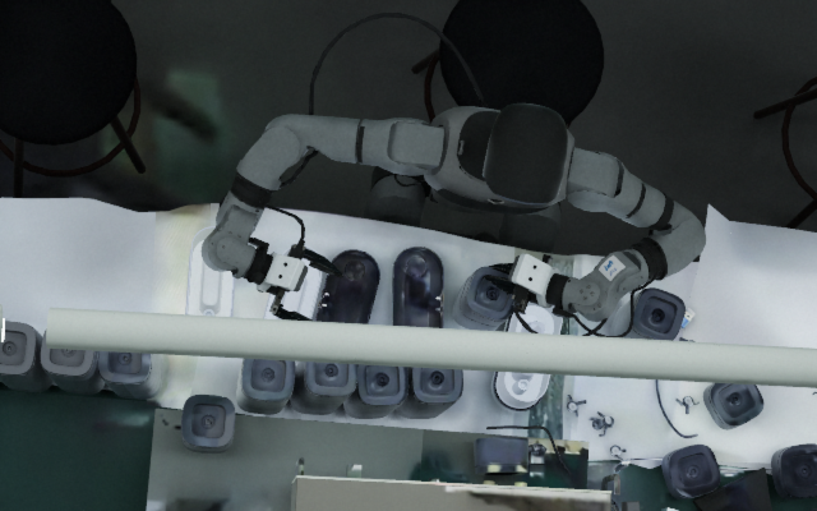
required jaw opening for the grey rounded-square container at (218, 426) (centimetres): 8
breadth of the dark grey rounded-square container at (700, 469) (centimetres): 9
